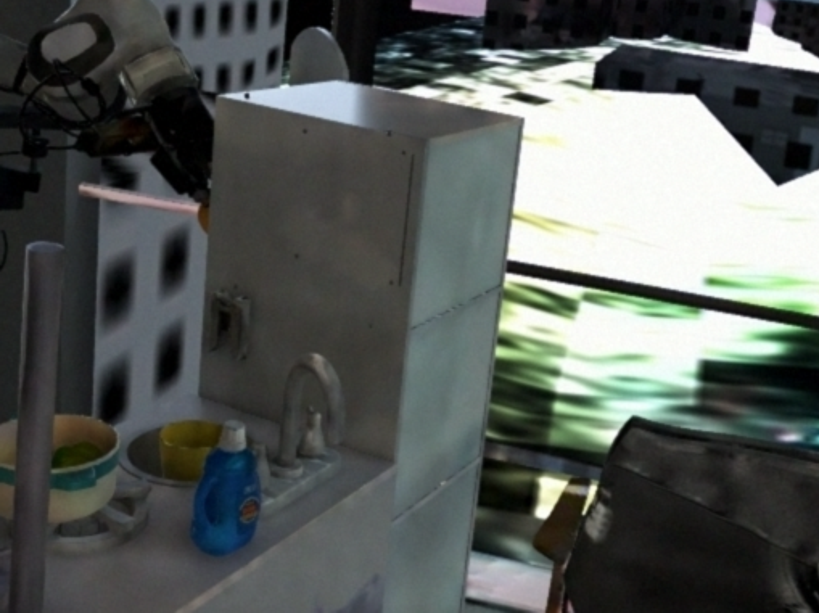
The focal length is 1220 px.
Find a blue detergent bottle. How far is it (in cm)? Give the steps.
Location: (229, 531)
Endpoints: (220, 556), (233, 452)
Size in pixels = √((233 − 220)² + (556 − 452)²) = 105 px
Actual size ≈ 10.1 cm
Distance = focal length × actual size / size in pixels = 1220 × 10.1 / 105 = 117.4 cm
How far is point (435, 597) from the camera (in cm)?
160.8
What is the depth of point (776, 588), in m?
2.225
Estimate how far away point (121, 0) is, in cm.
153.6
